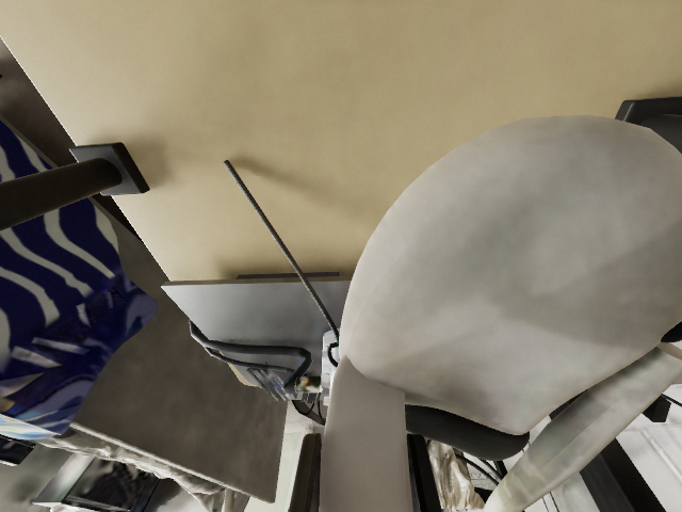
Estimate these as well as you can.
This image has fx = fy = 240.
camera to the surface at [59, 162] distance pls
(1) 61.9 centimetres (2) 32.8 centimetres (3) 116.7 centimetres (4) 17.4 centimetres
(3) 116.7 centimetres
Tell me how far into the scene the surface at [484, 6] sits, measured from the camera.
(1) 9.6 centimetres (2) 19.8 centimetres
(2) 19.8 centimetres
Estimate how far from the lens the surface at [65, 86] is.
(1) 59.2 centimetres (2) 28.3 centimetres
(2) 28.3 centimetres
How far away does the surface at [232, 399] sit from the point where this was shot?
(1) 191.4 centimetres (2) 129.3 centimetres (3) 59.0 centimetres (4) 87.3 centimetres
(2) 129.3 centimetres
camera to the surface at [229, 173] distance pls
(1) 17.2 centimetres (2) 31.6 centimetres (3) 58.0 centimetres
(2) 31.6 centimetres
